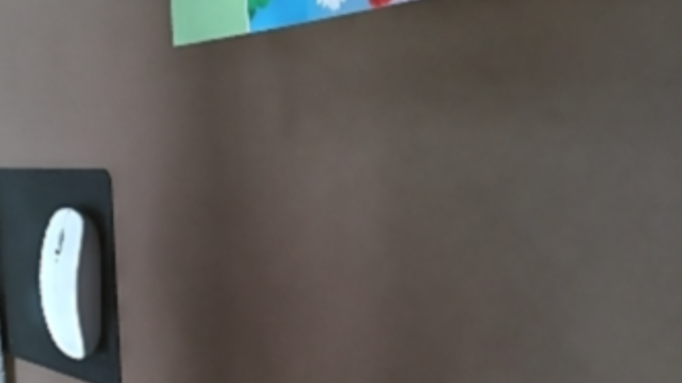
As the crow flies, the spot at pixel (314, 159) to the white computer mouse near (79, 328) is 10.4in.
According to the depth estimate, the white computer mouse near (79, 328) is 28.6in from the camera.
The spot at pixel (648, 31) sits 16.4in from the camera.
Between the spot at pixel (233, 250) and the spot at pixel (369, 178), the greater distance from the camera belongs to the spot at pixel (233, 250).
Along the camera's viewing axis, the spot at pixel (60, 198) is 30.7in out.
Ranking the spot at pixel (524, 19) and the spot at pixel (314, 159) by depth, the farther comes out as the spot at pixel (314, 159).
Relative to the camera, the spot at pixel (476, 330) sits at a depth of 19.1in.
